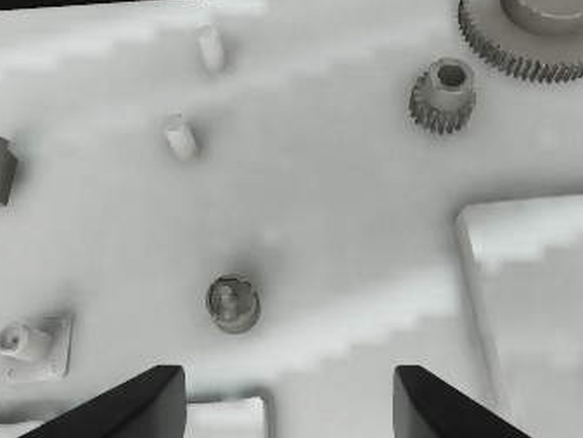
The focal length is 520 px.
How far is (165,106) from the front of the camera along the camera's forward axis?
0.639 feet

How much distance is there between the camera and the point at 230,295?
143mm

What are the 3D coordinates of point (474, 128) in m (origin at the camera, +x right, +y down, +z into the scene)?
(0.068, -0.033, 0.184)

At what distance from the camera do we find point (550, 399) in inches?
5.36

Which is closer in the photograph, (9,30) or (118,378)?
(118,378)

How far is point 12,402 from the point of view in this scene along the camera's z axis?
0.516 ft

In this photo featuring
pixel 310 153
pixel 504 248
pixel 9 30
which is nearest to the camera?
pixel 504 248

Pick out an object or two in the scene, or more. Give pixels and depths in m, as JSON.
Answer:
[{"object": "small dark grey cylinder", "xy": [239, 303], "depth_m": 0.151}, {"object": "large grey round gear", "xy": [519, 7], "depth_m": 0.183}, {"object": "small grey gear", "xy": [440, 111], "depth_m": 0.176}]

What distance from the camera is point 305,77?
0.197 metres

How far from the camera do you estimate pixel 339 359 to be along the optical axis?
0.513 feet

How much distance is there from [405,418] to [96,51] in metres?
0.190

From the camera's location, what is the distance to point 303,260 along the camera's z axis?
0.169m

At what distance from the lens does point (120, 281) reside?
169 mm

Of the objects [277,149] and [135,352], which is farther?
[277,149]

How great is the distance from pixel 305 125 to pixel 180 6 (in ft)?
0.263

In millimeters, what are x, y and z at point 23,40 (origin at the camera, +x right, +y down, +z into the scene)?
(-108, -73, 211)

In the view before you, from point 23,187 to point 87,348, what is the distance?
63 mm

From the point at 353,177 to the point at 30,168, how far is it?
0.114 m
